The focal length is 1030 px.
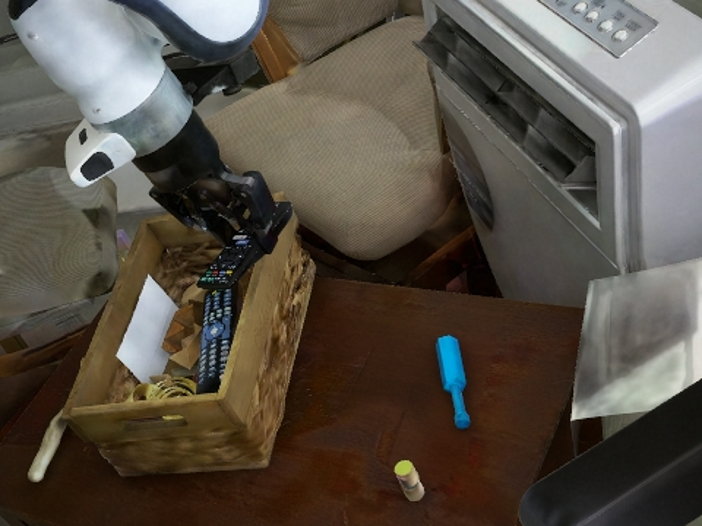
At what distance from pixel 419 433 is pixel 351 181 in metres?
0.56

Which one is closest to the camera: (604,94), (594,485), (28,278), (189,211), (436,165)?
(594,485)

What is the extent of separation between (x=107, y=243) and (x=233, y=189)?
34.87 inches

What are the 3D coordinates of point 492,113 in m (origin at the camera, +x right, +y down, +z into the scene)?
(0.148, -0.157, 1.089)

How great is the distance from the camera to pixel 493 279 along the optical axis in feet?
5.22

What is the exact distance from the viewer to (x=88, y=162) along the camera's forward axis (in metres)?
0.92

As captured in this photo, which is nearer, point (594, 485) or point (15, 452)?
point (594, 485)

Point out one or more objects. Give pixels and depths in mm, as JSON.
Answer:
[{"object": "wooden box", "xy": [272, 322], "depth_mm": 1121}, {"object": "small black remote", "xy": [233, 269], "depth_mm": 1023}, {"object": "white card", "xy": [148, 332], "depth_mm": 1209}, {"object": "yellow tape measure", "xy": [149, 390], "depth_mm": 1143}, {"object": "driftwood stick", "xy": [50, 434], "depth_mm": 1205}]

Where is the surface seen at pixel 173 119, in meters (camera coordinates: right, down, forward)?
(-0.158, -0.128, 0.916)

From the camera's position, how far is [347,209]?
1.48 m

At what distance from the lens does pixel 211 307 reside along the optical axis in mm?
1221

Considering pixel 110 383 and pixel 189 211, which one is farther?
pixel 110 383

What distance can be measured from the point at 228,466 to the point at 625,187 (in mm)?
492

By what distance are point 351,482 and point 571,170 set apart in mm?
372

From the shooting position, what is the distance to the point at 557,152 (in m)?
1.03

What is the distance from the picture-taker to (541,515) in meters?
0.38

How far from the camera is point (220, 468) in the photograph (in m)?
1.09

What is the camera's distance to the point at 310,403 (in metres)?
1.12
